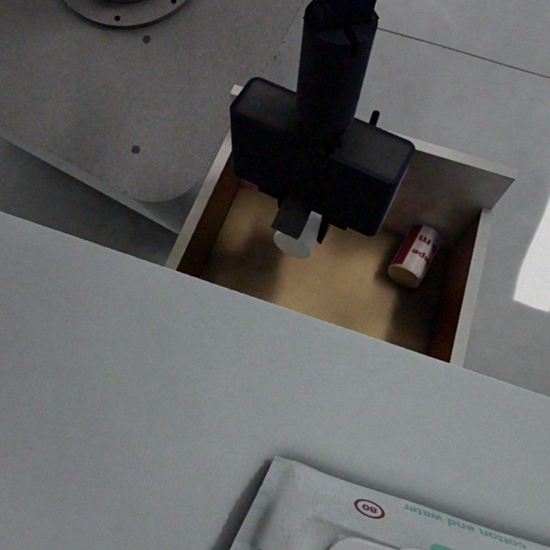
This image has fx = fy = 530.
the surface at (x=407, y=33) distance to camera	110cm
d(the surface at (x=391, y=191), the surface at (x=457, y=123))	75cm
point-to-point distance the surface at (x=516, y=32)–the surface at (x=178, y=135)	76cm
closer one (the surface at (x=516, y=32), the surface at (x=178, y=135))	the surface at (x=178, y=135)
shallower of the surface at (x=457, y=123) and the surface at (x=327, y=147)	the surface at (x=327, y=147)
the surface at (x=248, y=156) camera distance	47cm
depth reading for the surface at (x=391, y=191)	42cm
